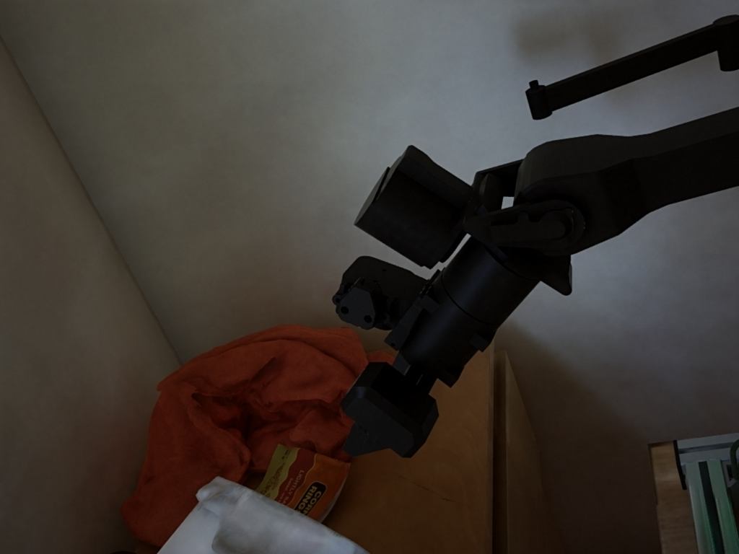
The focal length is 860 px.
Measured from the camera, the closer of the spot at pixel (234, 359) and the spot at pixel (238, 337) is the spot at pixel (234, 359).
The camera sees the spot at pixel (306, 244) at a depth of 130 cm.
Of the spot at pixel (16, 238) and the spot at pixel (278, 315), the one farther from the camera is the spot at pixel (278, 315).
The camera's distance to the spot at pixel (18, 406) comes out to 104 cm.
The segment joining the spot at pixel (278, 315) and the spot at pixel (306, 244) has a length of 14 cm.
